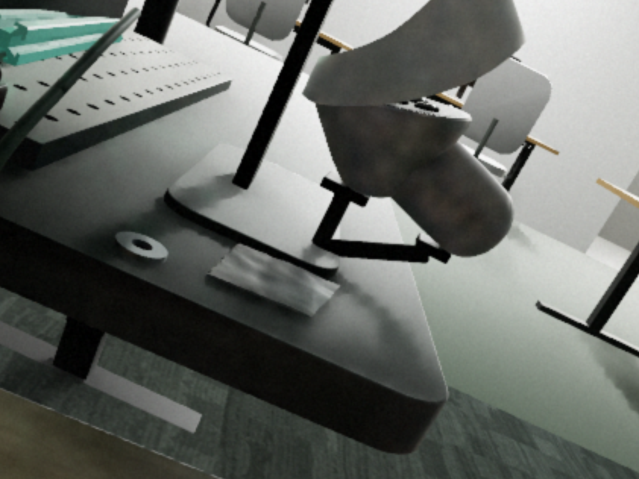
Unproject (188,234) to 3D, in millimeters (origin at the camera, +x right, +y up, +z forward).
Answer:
(-51, 2, 269)

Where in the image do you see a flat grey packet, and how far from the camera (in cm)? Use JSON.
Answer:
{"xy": [292, 278], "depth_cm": 26.7}

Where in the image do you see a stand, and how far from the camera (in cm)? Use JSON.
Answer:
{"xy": [311, 241], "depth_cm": 31.5}

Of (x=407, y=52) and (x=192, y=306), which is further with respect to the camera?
(x=407, y=52)

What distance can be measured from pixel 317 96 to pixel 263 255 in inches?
2.65

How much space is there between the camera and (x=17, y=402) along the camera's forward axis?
0.176 meters

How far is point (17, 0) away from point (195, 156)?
121mm

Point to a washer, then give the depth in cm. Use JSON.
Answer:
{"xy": [152, 256], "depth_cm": 22.7}

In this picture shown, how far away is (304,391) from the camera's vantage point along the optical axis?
22.3cm

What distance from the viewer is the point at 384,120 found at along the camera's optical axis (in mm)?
260

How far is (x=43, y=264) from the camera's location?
213mm

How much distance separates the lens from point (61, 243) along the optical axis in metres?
0.212

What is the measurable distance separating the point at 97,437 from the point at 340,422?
81 mm

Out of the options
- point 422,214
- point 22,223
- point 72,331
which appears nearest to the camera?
point 22,223

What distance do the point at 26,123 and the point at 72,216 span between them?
0.111ft

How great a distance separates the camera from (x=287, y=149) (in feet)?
1.735

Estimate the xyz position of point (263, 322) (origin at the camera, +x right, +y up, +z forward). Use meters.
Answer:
(-0.018, -0.027, 0.226)

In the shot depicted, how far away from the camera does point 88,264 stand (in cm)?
21.3

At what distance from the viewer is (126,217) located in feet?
0.839

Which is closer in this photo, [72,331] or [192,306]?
[192,306]
